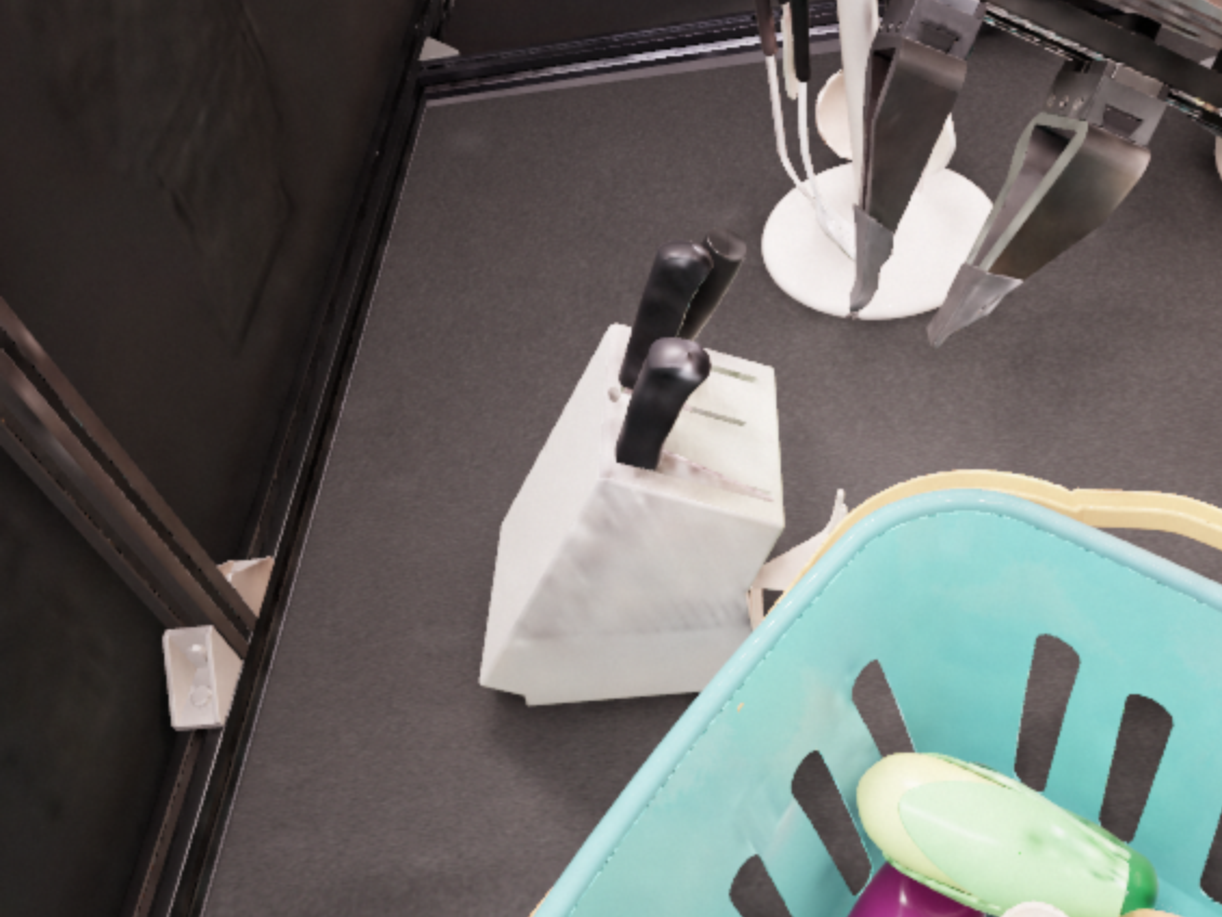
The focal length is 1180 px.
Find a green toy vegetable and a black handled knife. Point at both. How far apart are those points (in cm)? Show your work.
Green toy vegetable: pixel (937, 796), depth ≈ 34.3 cm
Black handled knife: pixel (662, 288), depth ≈ 36.5 cm
Offset in the image plane ≈ 16.8 cm
Depth offset = 36.5 - 34.3 = 2.2 cm
Straight-line distance = √(offset in the image plane² + depth offset²) = √(16.8² + 2.2²) = 16.9 cm
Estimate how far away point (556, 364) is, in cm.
59.4
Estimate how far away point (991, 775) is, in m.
0.353
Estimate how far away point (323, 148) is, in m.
0.674
